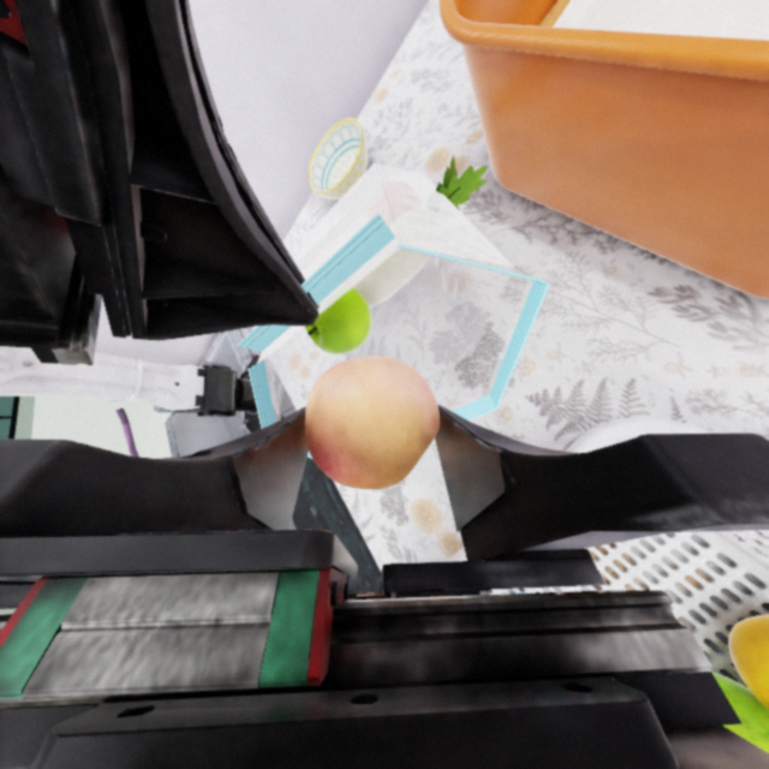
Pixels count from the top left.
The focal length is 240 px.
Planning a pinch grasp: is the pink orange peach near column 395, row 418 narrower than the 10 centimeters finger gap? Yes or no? yes
